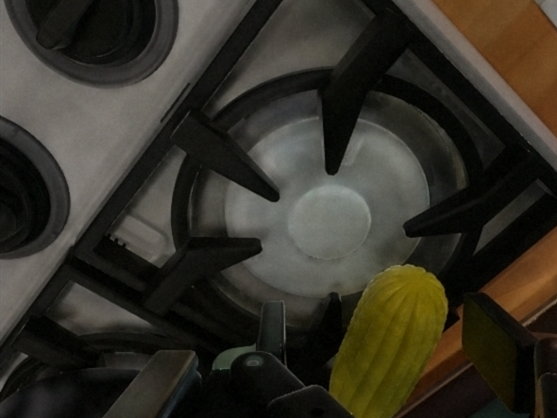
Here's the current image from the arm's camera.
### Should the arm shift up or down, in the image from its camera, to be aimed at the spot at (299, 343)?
down

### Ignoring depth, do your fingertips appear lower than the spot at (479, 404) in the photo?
no

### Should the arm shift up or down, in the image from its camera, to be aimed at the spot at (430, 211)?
up

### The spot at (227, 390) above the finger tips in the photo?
no

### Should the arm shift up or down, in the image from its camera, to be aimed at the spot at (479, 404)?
down

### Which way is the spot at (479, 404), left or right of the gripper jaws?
right

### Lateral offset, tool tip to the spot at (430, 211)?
2.1 centimeters right

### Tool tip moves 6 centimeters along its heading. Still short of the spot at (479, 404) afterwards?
no

